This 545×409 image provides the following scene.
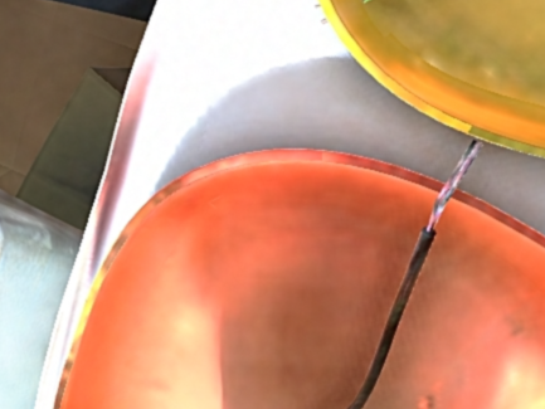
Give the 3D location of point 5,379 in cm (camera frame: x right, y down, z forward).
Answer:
(-15.2, 10.0, 29.2)

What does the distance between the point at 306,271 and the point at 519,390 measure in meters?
0.074

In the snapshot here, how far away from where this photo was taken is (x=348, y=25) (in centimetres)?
10.9

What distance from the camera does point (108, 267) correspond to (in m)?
0.123

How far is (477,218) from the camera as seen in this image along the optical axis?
122 mm

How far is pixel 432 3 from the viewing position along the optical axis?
0.423 ft

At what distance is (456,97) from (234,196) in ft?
0.187

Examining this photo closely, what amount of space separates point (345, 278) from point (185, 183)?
0.176 ft

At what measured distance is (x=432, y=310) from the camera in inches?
5.83

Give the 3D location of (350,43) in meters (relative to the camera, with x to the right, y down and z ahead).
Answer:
(0.015, -0.031, 0.106)

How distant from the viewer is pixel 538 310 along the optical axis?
142 millimetres

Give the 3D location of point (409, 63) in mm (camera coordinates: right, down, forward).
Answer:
(31, -32, 123)

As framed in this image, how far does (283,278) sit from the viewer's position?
0.149 metres

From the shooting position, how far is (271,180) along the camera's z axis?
0.439 feet

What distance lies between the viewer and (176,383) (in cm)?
16.0
